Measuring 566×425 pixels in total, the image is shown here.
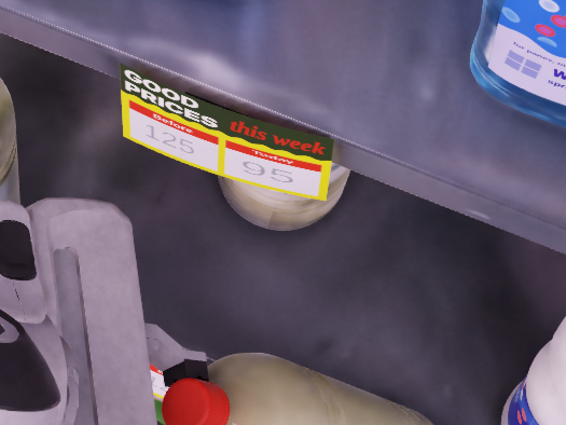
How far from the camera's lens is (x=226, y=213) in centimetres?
144.7

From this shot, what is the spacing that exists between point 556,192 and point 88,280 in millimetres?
240

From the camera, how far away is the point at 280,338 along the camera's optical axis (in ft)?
4.665

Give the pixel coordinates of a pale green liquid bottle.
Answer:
(294, 420)

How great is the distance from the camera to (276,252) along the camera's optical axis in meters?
1.440

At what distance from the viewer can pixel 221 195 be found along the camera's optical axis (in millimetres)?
1450

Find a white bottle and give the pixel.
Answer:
[561,422]

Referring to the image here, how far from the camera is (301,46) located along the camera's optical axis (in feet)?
3.500

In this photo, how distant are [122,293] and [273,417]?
106mm

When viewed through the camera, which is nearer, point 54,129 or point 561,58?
point 561,58

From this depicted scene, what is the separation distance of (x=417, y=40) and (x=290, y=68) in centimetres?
6.0

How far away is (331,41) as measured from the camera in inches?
42.09

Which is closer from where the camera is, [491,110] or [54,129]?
[491,110]

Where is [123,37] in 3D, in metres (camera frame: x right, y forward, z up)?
(-0.072, 1.061, 0.079)

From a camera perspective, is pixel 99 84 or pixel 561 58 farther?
pixel 99 84

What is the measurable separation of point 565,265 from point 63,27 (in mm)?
492

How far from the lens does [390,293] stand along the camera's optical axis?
4.717ft

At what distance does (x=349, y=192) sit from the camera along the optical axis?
1458mm

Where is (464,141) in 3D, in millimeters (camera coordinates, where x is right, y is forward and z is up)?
(81, 1058, 31)

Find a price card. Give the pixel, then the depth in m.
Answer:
[155, 127], 1.090 m
